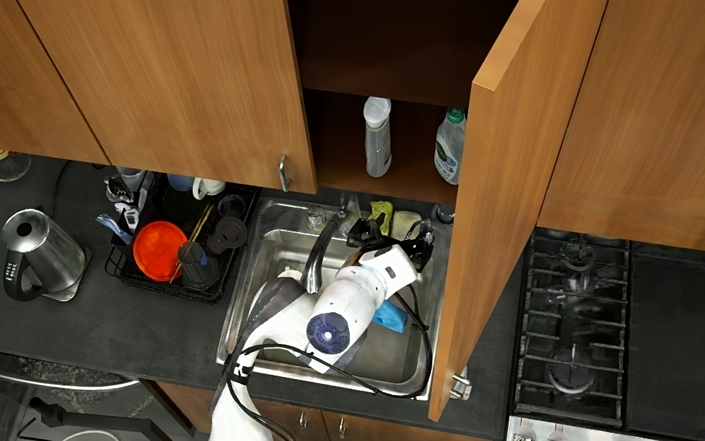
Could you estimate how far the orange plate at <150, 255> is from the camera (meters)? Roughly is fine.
2.2 metres
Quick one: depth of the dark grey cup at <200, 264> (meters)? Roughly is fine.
2.2 metres
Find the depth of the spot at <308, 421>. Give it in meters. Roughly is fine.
2.4 metres
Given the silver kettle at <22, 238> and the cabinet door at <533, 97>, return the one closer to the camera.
The cabinet door
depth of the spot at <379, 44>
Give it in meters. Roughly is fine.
1.5 metres
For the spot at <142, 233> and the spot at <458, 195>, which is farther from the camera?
The spot at <142, 233>
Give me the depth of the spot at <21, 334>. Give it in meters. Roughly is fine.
2.3 metres
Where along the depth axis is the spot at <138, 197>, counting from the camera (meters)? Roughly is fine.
2.3 metres
